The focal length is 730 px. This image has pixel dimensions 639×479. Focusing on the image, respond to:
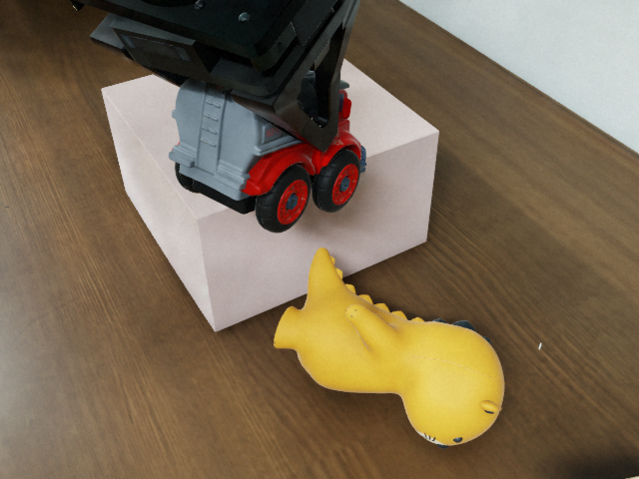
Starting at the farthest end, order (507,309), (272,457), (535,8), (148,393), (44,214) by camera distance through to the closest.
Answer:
(535,8)
(44,214)
(507,309)
(148,393)
(272,457)

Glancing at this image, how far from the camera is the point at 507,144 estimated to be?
67.5 cm

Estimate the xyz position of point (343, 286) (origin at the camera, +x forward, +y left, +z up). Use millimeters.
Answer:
(462, -16, -30)

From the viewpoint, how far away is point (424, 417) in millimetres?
412

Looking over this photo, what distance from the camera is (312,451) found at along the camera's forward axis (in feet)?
1.43

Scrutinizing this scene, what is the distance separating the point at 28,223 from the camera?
0.60m

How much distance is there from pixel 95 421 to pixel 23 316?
0.373 ft

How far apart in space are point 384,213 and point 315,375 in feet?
0.47

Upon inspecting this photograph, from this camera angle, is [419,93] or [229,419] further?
[419,93]

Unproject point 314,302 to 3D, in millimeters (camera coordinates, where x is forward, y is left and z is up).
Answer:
(451, 3, -39)

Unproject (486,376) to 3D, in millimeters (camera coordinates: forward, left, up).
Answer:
(408, -94, -77)

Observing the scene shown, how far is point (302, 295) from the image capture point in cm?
53.2

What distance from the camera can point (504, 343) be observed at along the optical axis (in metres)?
0.50

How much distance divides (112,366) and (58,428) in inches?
2.09

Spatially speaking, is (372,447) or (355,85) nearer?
(372,447)

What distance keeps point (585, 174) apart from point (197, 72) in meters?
0.47

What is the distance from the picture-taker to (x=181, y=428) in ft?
1.47

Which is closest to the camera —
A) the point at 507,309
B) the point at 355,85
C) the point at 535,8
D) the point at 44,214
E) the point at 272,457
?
the point at 272,457

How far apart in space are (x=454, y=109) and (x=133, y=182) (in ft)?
1.08

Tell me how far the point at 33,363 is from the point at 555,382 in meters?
0.35

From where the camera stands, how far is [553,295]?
52.9 centimetres

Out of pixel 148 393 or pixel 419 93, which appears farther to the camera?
pixel 419 93

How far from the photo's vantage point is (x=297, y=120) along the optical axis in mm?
289
